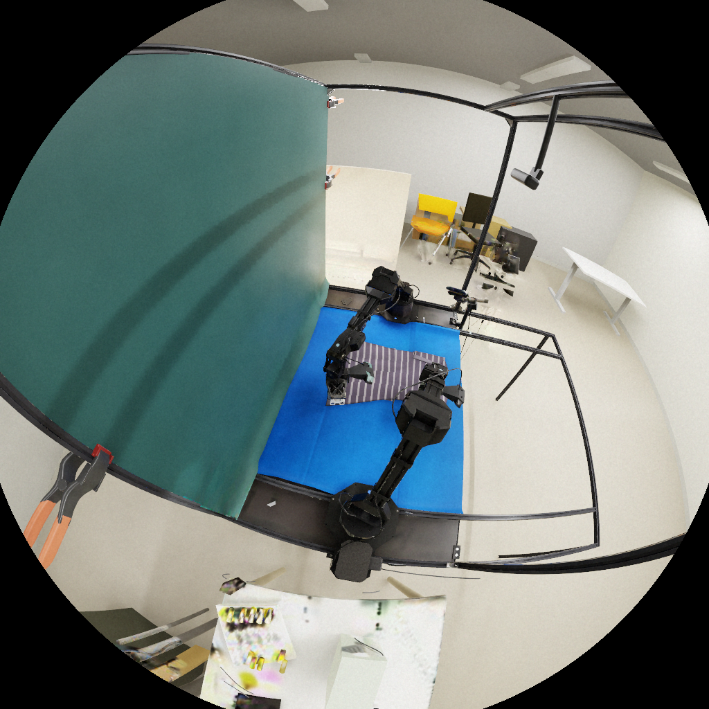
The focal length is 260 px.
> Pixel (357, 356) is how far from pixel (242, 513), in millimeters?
734 millimetres
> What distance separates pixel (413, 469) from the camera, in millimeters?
778 millimetres
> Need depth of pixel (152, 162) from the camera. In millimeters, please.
214 millimetres
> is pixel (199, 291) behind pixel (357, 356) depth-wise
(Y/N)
N
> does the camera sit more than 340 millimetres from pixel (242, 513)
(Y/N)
Y
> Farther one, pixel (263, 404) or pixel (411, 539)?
pixel (263, 404)
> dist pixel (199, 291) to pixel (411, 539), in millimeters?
842 millimetres
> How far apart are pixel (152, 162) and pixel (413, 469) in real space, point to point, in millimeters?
982 millimetres
